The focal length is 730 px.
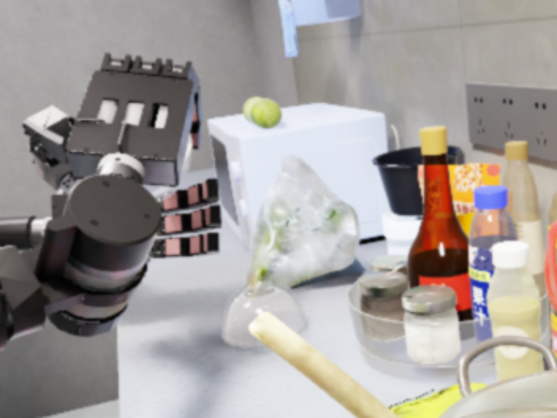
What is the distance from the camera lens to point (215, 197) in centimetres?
101.1

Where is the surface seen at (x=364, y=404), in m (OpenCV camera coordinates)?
(0.055, 0.123, 0.452)

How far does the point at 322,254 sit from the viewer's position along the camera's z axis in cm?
121.2

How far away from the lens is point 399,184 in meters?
1.153

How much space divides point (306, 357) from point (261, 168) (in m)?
0.943

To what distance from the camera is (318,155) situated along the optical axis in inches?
55.42

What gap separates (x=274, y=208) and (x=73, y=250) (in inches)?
27.25

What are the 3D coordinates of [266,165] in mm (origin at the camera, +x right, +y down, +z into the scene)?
(-19, -80, 1389)

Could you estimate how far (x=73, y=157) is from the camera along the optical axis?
0.752m

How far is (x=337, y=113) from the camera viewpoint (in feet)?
5.029

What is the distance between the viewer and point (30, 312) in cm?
54.7

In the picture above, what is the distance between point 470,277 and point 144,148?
401 mm

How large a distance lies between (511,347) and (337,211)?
0.462 metres

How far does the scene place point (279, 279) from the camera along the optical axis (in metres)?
1.248

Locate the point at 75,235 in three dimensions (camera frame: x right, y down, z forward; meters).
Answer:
(-0.145, 0.020, 0.551)

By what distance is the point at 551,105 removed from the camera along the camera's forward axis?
89.2 cm
